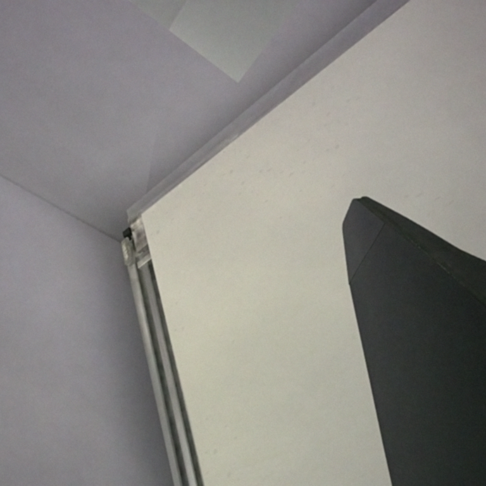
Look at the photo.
fingertip approach distance the spot at (238, 66) = 65 mm
side offset from the fingertips to the spot at (238, 66) = right by 26 mm
end effector tip to the spot at (268, 13) distance = 84 mm
